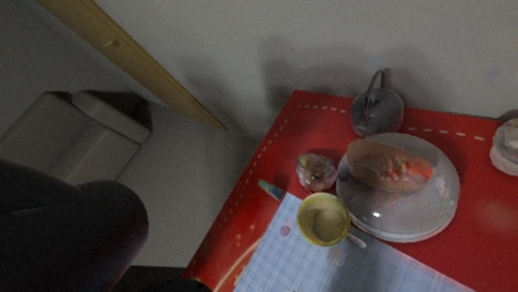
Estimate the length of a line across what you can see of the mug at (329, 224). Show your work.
True span ≈ 9.9 cm
Edge pixels: (304, 238), (349, 214)
Span in pixels = √((349 − 304)² + (238 − 214)²) = 51 px
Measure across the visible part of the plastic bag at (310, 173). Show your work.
True span ≈ 9.7 cm
Edge pixels: (298, 176), (334, 168)
Span in pixels = √((334 − 298)² + (176 − 168)²) = 37 px
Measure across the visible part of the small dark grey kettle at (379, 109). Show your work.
True span ≈ 12.0 cm
Edge pixels: (360, 94), (400, 125)
Span in pixels = √((400 − 360)² + (125 − 94)²) = 51 px
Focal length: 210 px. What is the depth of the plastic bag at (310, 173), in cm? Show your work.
Distance from the camera = focal length × true span ÷ span in pixels = 210 × 9.7 ÷ 37 = 55.1 cm
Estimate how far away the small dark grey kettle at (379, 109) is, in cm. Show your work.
Distance from the camera = focal length × true span ÷ span in pixels = 210 × 12.0 ÷ 51 = 49.4 cm
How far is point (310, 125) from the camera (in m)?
0.638
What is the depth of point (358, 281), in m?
0.411
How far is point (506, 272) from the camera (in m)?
0.335
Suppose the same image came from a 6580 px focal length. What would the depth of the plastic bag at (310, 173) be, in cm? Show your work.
Distance from the camera = focal length × true span ÷ span in pixels = 6580 × 9.7 ÷ 37 = 1725.0 cm
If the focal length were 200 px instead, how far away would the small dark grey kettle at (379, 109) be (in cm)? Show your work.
Distance from the camera = focal length × true span ÷ span in pixels = 200 × 12.0 ÷ 51 = 47.1 cm
